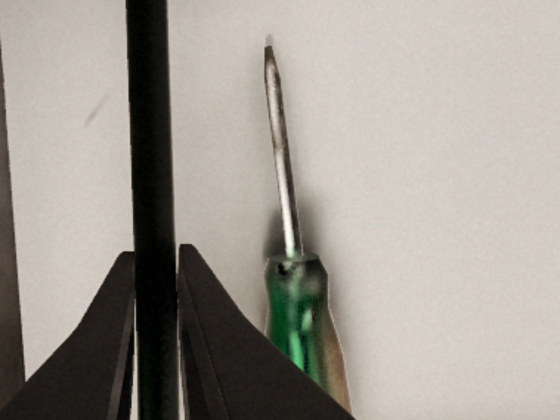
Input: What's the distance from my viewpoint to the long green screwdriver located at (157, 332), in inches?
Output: 4.3 inches.
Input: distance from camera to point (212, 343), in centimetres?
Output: 7.2 centimetres.
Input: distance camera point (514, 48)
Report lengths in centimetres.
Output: 19.7 centimetres.
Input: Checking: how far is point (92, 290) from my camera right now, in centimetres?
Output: 17.1 centimetres.
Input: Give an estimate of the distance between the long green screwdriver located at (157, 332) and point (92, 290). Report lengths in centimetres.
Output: 7.2 centimetres.
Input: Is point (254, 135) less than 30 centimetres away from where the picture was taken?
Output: Yes.
